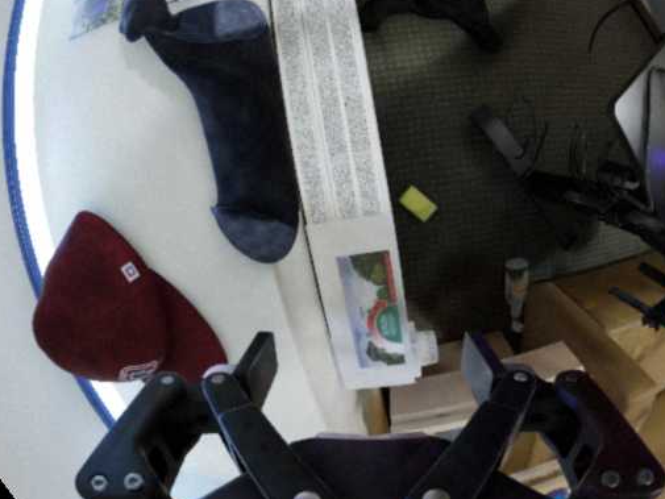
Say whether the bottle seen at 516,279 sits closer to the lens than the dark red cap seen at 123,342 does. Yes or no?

No

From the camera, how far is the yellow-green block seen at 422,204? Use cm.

96.7 centimeters

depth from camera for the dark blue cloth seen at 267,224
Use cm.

23.1 centimeters

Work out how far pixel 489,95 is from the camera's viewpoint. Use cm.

83.6 centimeters

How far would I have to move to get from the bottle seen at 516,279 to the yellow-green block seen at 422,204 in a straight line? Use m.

0.435 meters

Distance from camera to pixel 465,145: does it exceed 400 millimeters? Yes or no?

Yes

